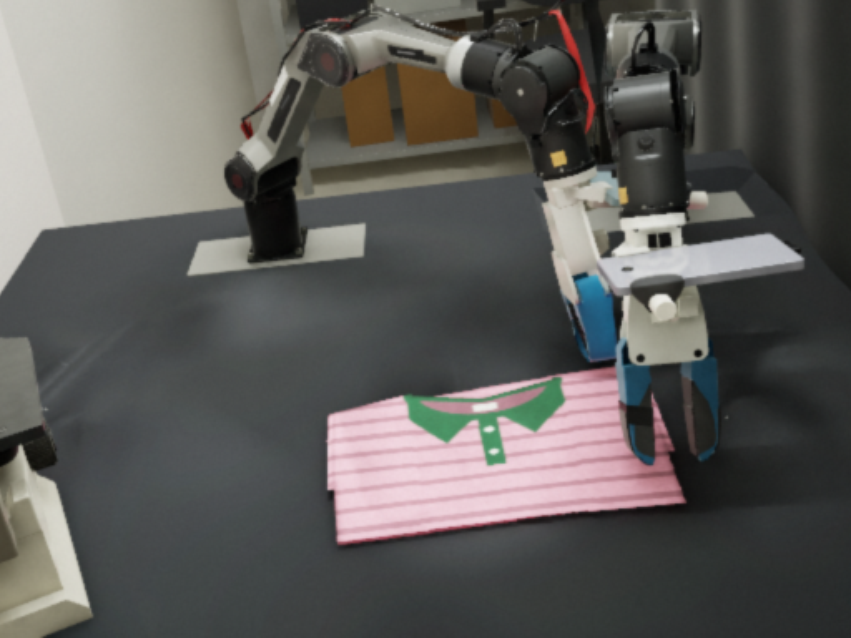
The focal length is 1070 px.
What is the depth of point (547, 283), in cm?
132.1
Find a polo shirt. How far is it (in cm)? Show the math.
Location: (378, 464)
Opposite edges: (327, 474), (667, 432)
Size in the image = sqrt((667 - 327)^2 + (474 - 432)^2) = 343 px
Actual size ≈ 32.4 cm
Distance from the camera = focal length * actual size / size in the image = 1070 * 32.4 / 343 = 101.1 cm
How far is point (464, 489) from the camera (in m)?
0.998
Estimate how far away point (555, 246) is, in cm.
111.5
